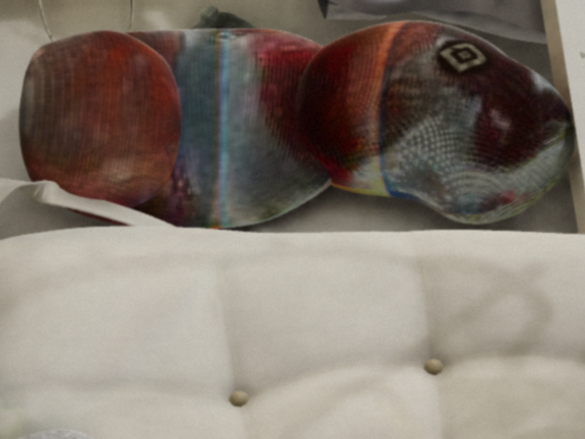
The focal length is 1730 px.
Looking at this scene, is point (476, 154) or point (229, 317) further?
point (476, 154)

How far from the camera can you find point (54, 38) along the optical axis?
0.712 m

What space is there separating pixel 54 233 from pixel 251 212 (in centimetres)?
8.9

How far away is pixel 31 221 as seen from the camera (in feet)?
2.121

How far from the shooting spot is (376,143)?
621 mm

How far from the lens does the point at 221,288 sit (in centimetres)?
55.0

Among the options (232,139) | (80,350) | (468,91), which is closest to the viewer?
(80,350)

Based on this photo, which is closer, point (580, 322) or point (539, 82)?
point (580, 322)

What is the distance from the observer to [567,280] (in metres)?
0.549

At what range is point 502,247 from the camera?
1.825ft

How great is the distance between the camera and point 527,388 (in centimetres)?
52.2

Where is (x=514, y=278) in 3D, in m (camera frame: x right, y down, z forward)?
(0.070, 0.019, 0.547)

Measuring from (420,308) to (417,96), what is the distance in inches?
3.66

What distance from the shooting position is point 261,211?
25.10 inches

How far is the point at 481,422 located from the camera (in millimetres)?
515

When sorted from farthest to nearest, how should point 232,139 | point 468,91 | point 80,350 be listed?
1. point 232,139
2. point 468,91
3. point 80,350

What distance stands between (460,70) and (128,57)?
4.90 inches

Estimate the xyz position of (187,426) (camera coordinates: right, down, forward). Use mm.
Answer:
(-31, 61, 514)

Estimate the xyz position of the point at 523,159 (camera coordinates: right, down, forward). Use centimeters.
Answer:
(8.1, -2.1, 61.0)

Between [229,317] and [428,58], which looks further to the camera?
[428,58]

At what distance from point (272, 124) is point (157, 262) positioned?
107 mm

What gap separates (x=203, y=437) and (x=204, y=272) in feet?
0.205

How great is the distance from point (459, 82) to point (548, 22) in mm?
62
